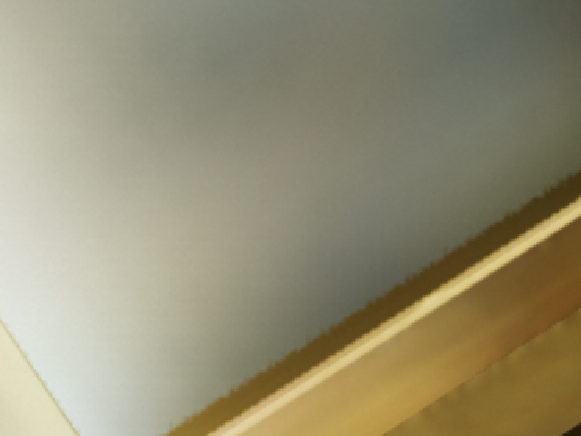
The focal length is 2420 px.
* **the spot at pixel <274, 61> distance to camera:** 1030 mm.
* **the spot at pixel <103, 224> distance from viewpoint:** 1034 mm.
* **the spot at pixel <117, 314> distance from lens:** 1051 mm.
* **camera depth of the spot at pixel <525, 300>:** 1103 mm.
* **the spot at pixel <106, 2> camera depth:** 998 mm.
